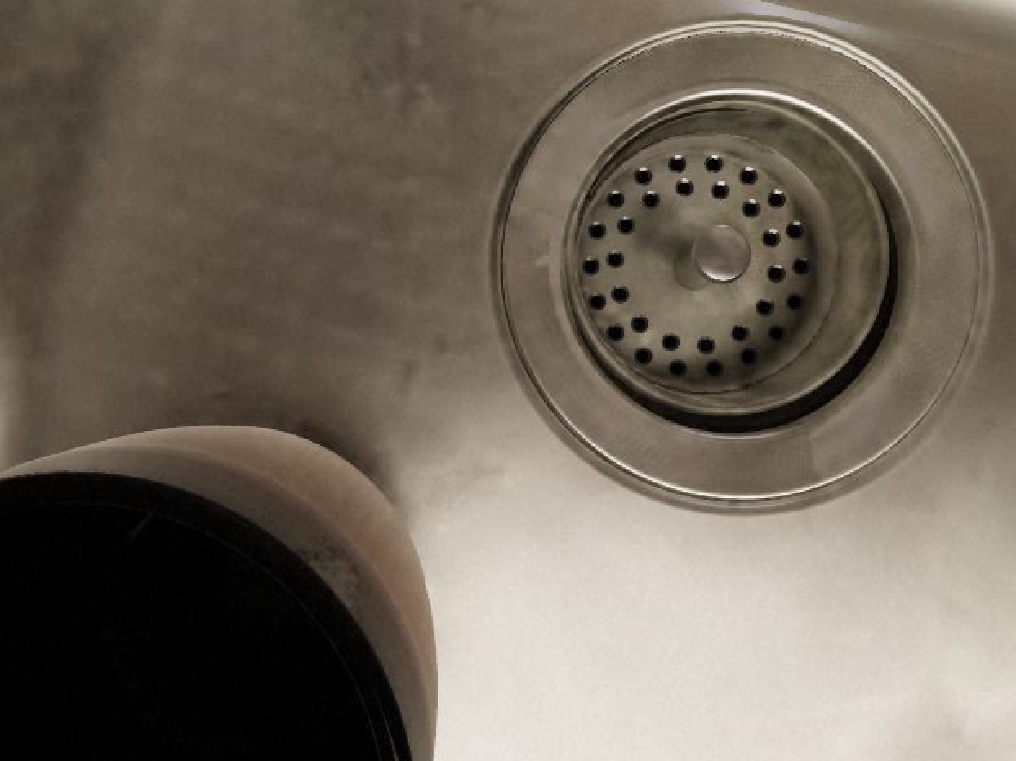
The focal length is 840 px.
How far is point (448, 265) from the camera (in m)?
0.209
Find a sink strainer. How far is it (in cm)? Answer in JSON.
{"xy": [763, 286], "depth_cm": 23.3}
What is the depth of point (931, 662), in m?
0.203
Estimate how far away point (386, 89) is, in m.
0.211
